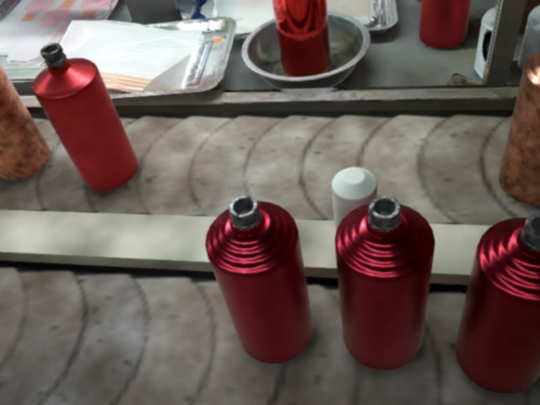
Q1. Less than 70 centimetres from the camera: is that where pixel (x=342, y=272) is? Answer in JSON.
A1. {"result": true}

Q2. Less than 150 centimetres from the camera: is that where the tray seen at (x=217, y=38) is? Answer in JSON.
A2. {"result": true}

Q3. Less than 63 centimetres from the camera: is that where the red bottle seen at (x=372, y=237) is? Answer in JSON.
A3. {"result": true}

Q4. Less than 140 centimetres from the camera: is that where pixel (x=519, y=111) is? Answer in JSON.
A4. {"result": true}

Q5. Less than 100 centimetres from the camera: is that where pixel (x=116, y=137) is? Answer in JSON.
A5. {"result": true}

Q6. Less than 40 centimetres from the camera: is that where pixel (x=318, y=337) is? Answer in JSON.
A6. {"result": false}

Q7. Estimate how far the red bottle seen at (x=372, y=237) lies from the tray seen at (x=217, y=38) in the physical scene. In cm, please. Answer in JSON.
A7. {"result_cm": 64.3}

